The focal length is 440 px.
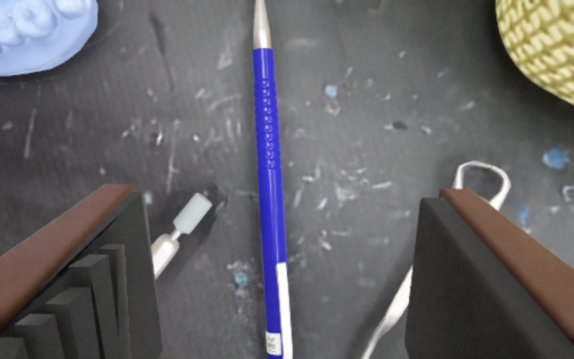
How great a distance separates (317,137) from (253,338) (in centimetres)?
7.0

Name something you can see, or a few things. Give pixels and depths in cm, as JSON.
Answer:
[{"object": "steel caliper", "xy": [398, 309], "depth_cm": 14.0}, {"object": "grey mounted bur", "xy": [198, 203], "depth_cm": 13.4}]

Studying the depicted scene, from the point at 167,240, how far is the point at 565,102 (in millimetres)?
134

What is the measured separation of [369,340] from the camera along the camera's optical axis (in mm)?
142

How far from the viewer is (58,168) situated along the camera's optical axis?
14.7cm

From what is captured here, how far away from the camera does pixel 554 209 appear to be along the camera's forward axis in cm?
14.5

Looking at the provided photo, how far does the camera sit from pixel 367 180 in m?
0.146

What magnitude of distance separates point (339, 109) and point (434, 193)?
0.137 feet

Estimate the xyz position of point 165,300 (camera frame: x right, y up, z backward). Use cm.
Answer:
(-4.0, -4.0, -14.7)

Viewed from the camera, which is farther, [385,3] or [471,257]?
[385,3]

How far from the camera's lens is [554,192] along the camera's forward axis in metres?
0.145

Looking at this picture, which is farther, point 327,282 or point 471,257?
point 327,282

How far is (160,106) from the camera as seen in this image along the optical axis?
0.480 feet

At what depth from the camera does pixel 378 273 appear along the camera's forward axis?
14.6cm

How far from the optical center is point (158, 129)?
5.76 inches

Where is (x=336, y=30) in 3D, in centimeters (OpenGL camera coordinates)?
(1.6, 4.9, -14.5)
